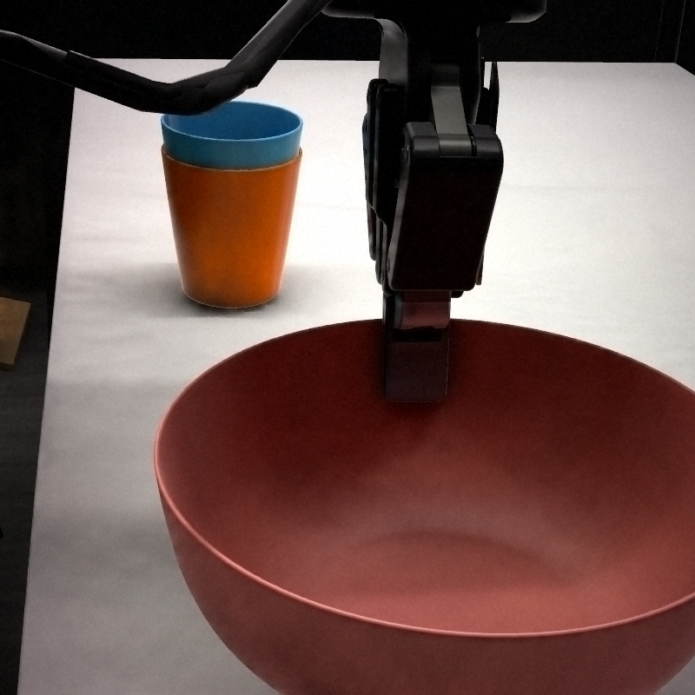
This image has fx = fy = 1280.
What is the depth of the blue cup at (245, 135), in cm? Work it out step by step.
Physical size ≈ 7.3 cm
Edge pixels: (162, 135), (301, 135)
Size in the image = 301 − 162 = 139 px
Depth = focal length × physical size ÷ size in the image = 1280 × 7.3 ÷ 139 = 67.2 cm
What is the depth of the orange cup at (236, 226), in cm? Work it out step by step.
Physical size ≈ 6.5 cm
Edge pixels: (172, 225), (291, 228)
Size in the image = √((291 − 172)² + (228 − 225)²) = 119 px
Depth = focal length × physical size ÷ size in the image = 1280 × 6.5 ÷ 119 = 69.9 cm
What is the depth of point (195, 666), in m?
0.446
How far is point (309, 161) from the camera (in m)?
0.963
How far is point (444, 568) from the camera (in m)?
0.410
